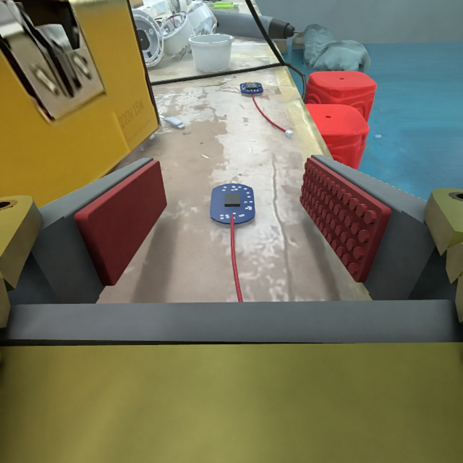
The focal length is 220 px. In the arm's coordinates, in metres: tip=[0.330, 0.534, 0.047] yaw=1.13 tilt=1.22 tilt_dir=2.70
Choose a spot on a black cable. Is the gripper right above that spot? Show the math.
Black cable: at (198, 76)
Where the gripper would land: (232, 197)
Gap right in the image ≈ -0.039 m
Gap up in the image ≈ 0.218 m
Image right, in the arm's axes = (cos(yaw), sin(yaw)) = (cos(1.13), sin(1.13)) = (0.427, 0.904)
Image up, in the arm's axes = (-sin(yaw), cos(yaw)) = (-0.904, 0.427)
Move = gap right × image right + gap up × image up = -0.039 × (0.427, 0.904) + 0.218 × (-0.904, 0.427) = (-0.214, 0.058) m
Goal = tip + move = (0.330, 0.534) + (-0.214, 0.058) = (0.116, 0.592) m
Distance to move = √((-0.214)² + 0.058²) = 0.222 m
Lined up (within 0.02 m)? 0.222 ≥ 0.02, so no
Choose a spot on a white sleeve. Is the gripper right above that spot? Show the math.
White sleeve: at (216, 51)
Where the gripper would land: (232, 197)
Gap right in the image ≈ -0.018 m
Gap up in the image ≈ 0.244 m
Image right, in the arm's axes = (cos(yaw), sin(yaw)) = (cos(1.13), sin(1.13)) = (0.427, 0.904)
Image up, in the arm's axes = (-sin(yaw), cos(yaw)) = (-0.904, 0.427)
Move = gap right × image right + gap up × image up = -0.018 × (0.427, 0.904) + 0.244 × (-0.904, 0.427) = (-0.228, 0.088) m
Goal = tip + move = (0.330, 0.534) + (-0.228, 0.088) = (0.102, 0.622) m
Distance to move = √((-0.228)² + 0.088²) = 0.244 m
Lined up (within 0.02 m)? 0.244 ≥ 0.02, so no
